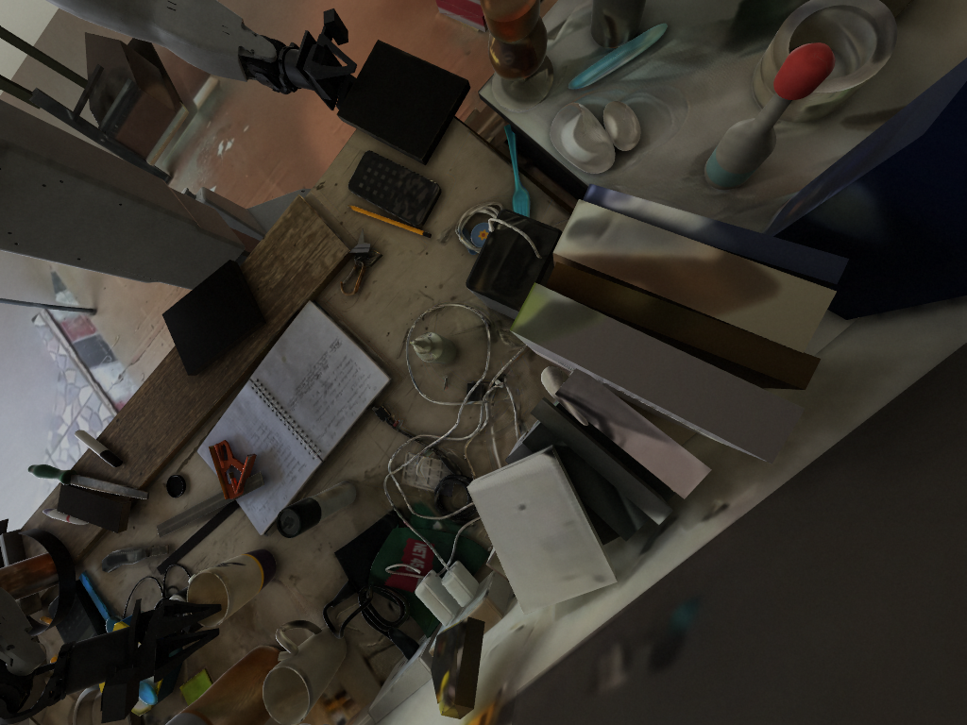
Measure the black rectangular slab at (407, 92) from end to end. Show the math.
Real span ≈ 15.5 cm
Edges: (381, 142), (425, 60)
Apparent span = √((425 − 381)² + (142 − 60)²) = 93 px
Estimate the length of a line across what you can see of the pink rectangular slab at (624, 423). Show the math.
Real span ≈ 3.5 cm
Edges: (612, 440), (635, 409)
Apparent span = √((635 − 612)² + (440 − 409)²) = 39 px
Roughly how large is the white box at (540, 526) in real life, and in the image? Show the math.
Real span ≈ 14.5 cm
Edges: (511, 462), (572, 598)
Apparent span = √((572 − 511)² + (598 − 462)²) = 149 px
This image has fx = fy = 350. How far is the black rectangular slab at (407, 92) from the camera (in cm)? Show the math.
Depth = focal length × real span ÷ apparent span = 350 × 15.5 ÷ 93 = 58.3 cm
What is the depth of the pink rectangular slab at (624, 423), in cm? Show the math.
Depth = focal length × real span ÷ apparent span = 350 × 3.5 ÷ 39 = 31.4 cm
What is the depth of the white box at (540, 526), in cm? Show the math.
Depth = focal length × real span ÷ apparent span = 350 × 14.5 ÷ 149 = 34.1 cm
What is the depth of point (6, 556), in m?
0.75
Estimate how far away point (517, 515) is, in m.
0.36
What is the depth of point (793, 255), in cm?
25.6
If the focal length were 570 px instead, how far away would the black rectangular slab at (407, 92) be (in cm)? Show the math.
Depth = focal length × real span ÷ apparent span = 570 × 15.5 ÷ 93 = 95.0 cm
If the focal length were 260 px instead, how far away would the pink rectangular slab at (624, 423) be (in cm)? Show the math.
Depth = focal length × real span ÷ apparent span = 260 × 3.5 ÷ 39 = 23.3 cm
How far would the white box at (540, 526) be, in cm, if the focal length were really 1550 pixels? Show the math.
Depth = focal length × real span ÷ apparent span = 1550 × 14.5 ÷ 149 = 150.8 cm
